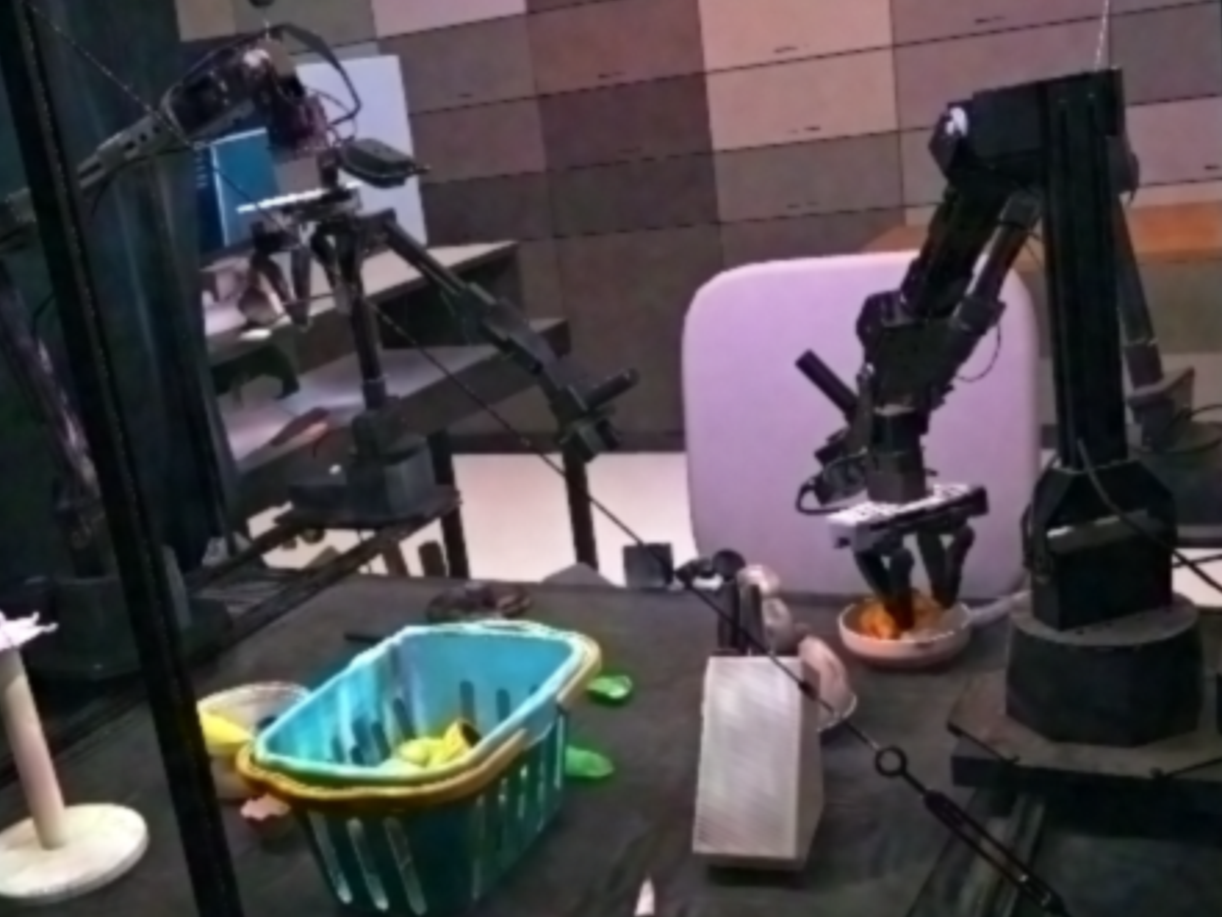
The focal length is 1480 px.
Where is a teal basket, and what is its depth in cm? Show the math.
Pixel: (480, 660)
Opposite edges: (314, 861), (590, 640)
Apparent size = sqrt((590 - 314)**2 + (861 - 640)**2) = 354 px
Actual size ~ 26.2 cm
Distance = focal length * actual size / apparent size = 1480 * 26.2 / 354 = 109.5 cm
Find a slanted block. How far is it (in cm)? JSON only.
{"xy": [749, 757], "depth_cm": 100.6}
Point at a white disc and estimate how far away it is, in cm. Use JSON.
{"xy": [73, 862], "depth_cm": 114.1}
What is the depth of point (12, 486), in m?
1.63
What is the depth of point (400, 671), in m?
1.17
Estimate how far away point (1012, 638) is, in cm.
105.0
